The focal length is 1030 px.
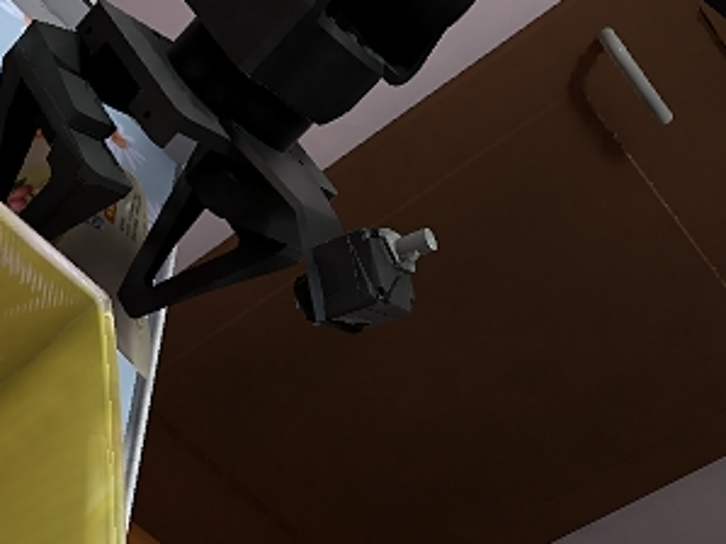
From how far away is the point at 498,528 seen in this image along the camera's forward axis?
68.55 inches

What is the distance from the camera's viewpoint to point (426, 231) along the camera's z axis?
32.2 centimetres

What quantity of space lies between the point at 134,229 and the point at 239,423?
1.13 metres

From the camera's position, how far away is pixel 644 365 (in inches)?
60.88

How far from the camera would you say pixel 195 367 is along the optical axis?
150.5 centimetres

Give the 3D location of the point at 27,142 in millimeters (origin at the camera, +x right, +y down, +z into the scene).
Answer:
(-117, -45, 347)

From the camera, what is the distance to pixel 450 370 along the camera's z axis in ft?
5.03

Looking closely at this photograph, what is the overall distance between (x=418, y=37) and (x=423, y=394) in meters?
1.22

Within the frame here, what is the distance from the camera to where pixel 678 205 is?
4.584 ft

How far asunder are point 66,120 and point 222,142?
0.164 feet

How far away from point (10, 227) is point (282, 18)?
4.11 inches

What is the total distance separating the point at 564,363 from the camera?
153.6cm

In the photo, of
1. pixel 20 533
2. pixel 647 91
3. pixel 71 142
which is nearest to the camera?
pixel 20 533

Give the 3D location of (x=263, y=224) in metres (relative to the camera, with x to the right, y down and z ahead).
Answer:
(-0.037, -0.018, 0.380)

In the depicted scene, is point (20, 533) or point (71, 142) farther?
point (71, 142)

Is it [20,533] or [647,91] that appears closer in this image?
[20,533]

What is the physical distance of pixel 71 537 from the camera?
25.5 centimetres

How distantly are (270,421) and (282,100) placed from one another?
1268mm

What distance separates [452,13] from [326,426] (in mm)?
1273

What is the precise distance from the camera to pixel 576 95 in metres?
1.29

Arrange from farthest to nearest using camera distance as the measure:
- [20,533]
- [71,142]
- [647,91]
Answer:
[647,91] → [71,142] → [20,533]

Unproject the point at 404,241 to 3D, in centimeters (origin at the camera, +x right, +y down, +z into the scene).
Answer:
(1.2, -1.0, 32.2)
